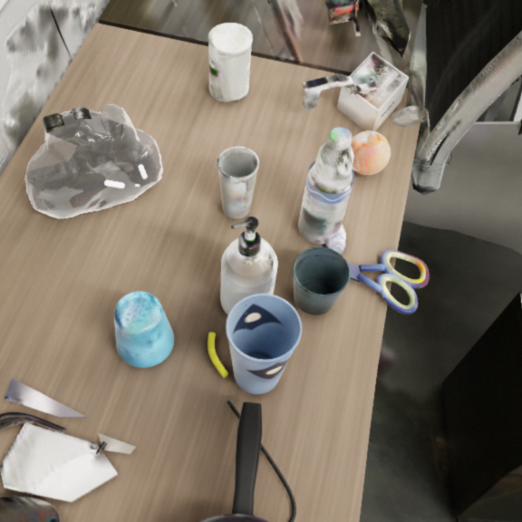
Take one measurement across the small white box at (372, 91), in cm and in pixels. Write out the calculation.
True size ≈ 11.3 cm
Edges: (351, 119), (393, 65)
Size in the image = √((393 − 351)² + (119 − 65)²) = 68 px
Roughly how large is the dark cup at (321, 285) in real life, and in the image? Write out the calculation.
True size ≈ 9.2 cm
Edges: (321, 247), (321, 314)
Size in the image = 314 − 247 = 67 px
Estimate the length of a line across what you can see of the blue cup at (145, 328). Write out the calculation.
True size ≈ 7.4 cm
Edges: (115, 331), (171, 327)
Size in the image = √((171 − 115)² + (331 − 327)²) = 56 px
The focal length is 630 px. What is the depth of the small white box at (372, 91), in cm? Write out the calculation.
Distance from the camera = focal length × true size ÷ size in the image = 630 × 11.3 ÷ 68 = 104.7 cm
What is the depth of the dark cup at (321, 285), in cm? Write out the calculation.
Distance from the camera = focal length × true size ÷ size in the image = 630 × 9.2 ÷ 67 = 86.5 cm
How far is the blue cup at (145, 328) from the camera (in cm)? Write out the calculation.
Distance from the camera = focal length × true size ÷ size in the image = 630 × 7.4 ÷ 56 = 83.2 cm
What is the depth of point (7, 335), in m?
0.843
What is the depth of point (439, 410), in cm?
154.0
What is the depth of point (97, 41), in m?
1.155
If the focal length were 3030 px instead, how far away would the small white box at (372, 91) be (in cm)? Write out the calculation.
Distance from the camera = focal length × true size ÷ size in the image = 3030 × 11.3 ÷ 68 = 503.5 cm
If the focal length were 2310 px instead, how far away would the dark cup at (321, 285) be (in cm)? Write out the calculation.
Distance from the camera = focal length × true size ÷ size in the image = 2310 × 9.2 ÷ 67 = 317.2 cm
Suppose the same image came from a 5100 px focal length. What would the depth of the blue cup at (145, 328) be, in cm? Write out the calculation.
Distance from the camera = focal length × true size ÷ size in the image = 5100 × 7.4 ÷ 56 = 673.9 cm
